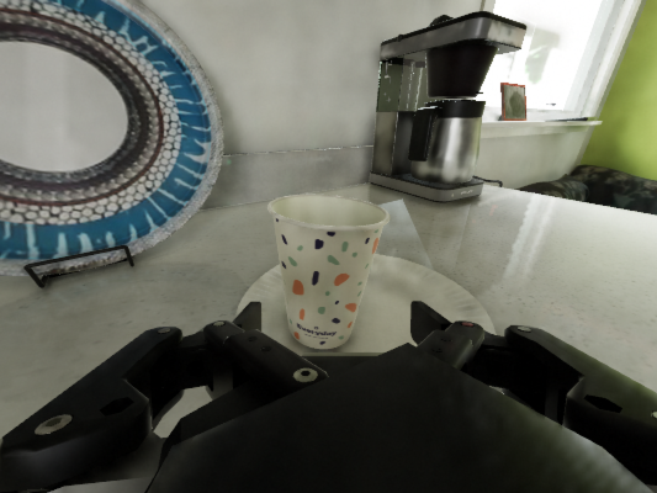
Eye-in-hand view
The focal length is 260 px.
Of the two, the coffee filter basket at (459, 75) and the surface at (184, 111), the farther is the coffee filter basket at (459, 75).
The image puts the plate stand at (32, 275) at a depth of 27.5 centimeters.
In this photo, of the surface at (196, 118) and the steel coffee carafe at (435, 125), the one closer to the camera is the surface at (196, 118).
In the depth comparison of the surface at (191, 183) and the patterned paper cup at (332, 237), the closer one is the patterned paper cup at (332, 237).
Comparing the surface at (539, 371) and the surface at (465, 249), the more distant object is the surface at (465, 249).
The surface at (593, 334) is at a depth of 24.4 centimeters.
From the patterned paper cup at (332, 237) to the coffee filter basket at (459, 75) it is 57.4 centimeters.
